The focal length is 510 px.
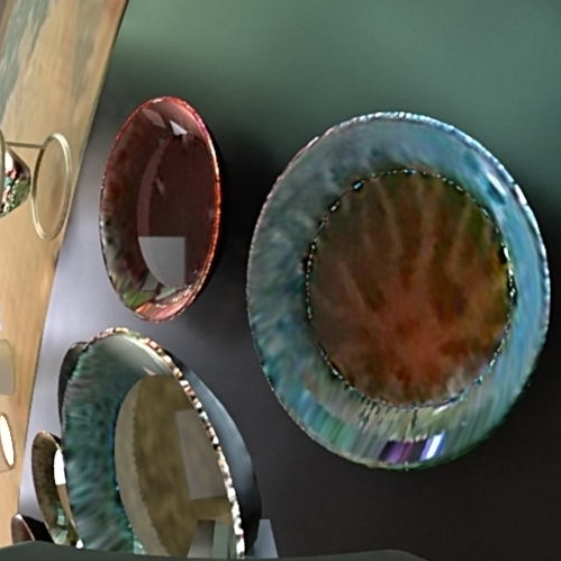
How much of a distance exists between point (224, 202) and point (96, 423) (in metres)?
0.08

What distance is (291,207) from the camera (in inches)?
5.59

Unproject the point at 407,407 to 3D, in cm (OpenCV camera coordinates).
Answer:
(3.2, 3.3, 12.6)

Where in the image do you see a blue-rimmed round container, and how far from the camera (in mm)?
(383,205), 129 mm

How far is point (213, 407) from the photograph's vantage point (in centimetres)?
10.0

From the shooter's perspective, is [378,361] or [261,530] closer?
[261,530]

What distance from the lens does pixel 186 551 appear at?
12.0 cm

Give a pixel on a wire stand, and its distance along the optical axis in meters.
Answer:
[68, 162], 0.299 meters

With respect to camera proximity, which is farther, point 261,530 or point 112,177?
point 112,177

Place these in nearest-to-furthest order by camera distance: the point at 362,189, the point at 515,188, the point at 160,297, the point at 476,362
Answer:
the point at 515,188
the point at 476,362
the point at 362,189
the point at 160,297

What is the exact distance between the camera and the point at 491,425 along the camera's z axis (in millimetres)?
98

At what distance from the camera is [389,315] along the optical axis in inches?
5.10

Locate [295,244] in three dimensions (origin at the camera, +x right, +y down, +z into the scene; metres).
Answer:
(0.004, -0.010, 0.146)

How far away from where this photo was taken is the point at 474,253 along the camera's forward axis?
112 millimetres

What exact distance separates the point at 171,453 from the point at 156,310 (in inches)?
2.98

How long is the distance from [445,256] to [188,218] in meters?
0.10

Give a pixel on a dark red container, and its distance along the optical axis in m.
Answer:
(174,197), 0.194 m

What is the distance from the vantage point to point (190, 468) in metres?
0.12

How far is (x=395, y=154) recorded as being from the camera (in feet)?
0.40
